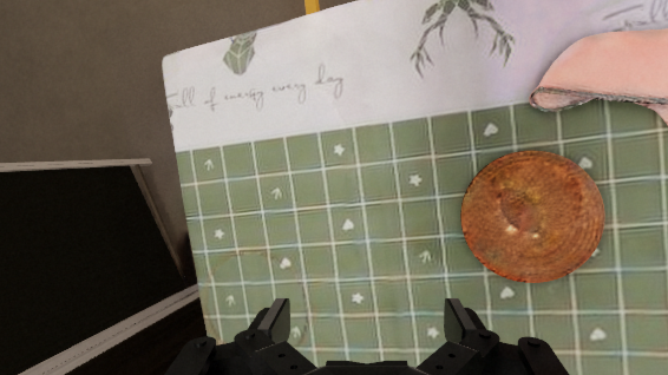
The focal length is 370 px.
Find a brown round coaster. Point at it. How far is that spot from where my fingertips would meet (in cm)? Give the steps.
Where the fingertips would meet: pixel (367, 310), depth: about 20.7 cm
Brown round coaster: pixel (523, 208), depth: about 42.3 cm
Forward = object depth - fingertip depth = 42.3 - 20.7 = 21.6 cm
Right of the fingertips: about 18.0 cm
Down from the fingertips: about -4.6 cm
Distance = sqrt(forward^2 + right^2 + down^2) = sqrt(21.6^2 + 18.0^2 + (-4.6)^2) = 28.5 cm
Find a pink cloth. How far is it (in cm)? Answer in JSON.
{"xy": [655, 72], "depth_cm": 37.0}
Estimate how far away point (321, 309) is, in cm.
50.3
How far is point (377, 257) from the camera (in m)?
0.477
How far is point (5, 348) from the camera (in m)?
0.826
